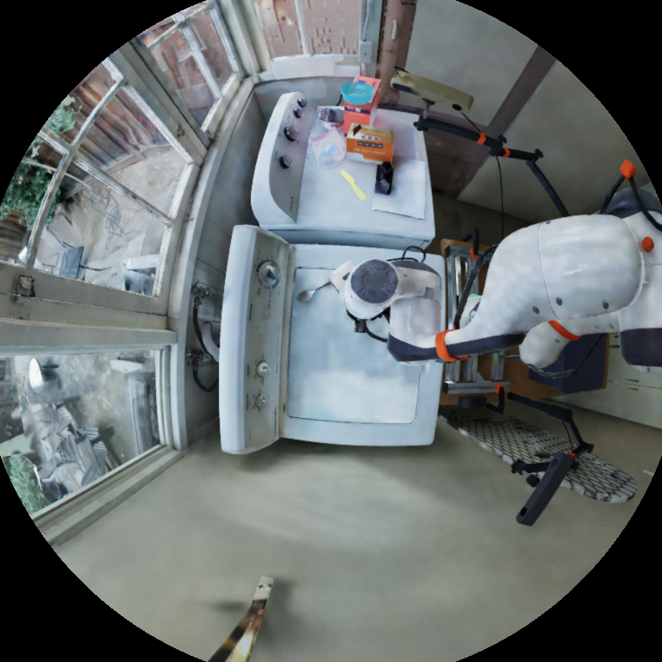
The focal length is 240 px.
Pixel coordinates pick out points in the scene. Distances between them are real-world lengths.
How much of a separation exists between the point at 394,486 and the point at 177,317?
82.3 centimetres

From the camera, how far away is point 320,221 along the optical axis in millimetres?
801

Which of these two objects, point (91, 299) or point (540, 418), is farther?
point (540, 418)

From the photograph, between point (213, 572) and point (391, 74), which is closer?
point (213, 572)

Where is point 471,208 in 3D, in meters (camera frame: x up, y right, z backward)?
(1.062, 1.219, -1.678)

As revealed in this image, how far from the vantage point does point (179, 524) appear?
0.334 meters

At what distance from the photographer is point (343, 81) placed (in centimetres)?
74.7

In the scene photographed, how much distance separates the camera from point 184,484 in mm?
484

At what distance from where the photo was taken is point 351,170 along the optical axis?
0.806 metres

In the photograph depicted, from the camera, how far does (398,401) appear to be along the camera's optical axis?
769 mm

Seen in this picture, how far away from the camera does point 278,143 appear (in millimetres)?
673

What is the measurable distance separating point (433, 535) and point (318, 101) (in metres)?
1.791

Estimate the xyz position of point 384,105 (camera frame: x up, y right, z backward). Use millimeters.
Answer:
(1228, 294, -902)

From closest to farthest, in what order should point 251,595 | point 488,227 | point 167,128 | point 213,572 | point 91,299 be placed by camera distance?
point 251,595 < point 213,572 < point 91,299 < point 167,128 < point 488,227

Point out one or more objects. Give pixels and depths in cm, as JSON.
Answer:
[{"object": "black holder", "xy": [386, 174], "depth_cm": 77.8}, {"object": "clear plastic bag", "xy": [327, 142], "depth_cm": 71.1}, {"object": "orange box", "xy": [360, 149], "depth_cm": 73.2}, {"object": "blue bowl", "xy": [348, 90], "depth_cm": 58.2}, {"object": "casement window", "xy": [201, 105], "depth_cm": 52.5}]

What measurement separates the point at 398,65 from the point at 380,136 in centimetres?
55.4

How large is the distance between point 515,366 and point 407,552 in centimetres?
77.2

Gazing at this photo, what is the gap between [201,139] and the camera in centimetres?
59.2
